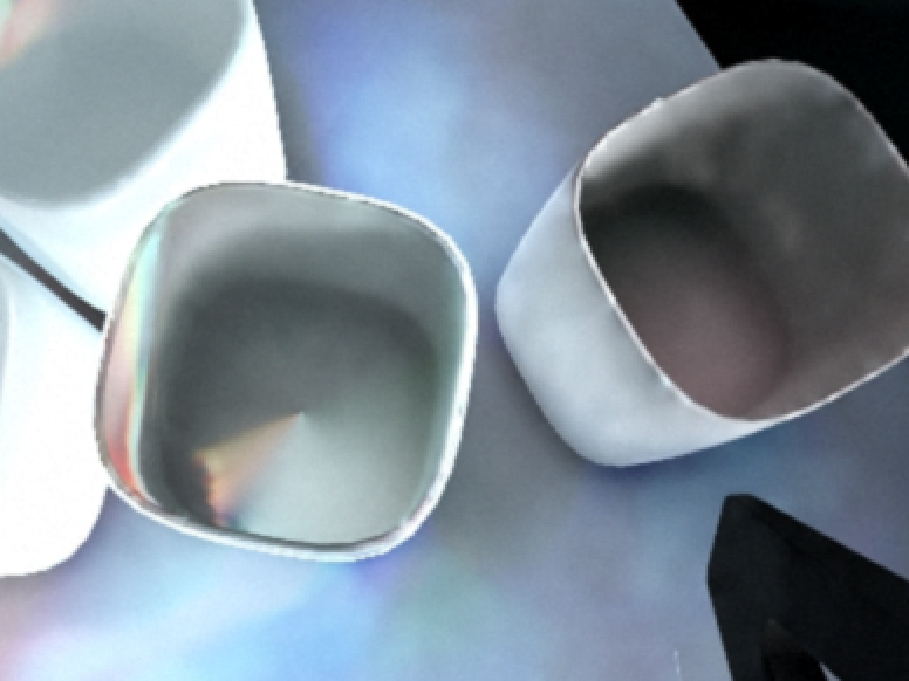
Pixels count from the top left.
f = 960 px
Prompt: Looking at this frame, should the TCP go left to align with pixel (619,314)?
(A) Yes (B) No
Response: B

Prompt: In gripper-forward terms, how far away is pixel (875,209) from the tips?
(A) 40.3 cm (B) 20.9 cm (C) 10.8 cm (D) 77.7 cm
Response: C

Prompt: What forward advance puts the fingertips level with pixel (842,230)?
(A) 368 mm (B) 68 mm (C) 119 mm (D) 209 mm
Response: C

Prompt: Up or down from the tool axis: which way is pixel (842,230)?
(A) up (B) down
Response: B

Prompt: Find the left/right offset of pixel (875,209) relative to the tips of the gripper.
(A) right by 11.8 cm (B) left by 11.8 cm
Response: A

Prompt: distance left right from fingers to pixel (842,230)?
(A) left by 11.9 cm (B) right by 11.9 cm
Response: B

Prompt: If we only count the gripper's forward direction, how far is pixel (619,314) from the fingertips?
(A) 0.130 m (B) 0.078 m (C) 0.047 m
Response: B

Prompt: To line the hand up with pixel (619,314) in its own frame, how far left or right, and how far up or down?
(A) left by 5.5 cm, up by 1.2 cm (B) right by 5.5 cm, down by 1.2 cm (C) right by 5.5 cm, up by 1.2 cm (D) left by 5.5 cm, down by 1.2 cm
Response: B

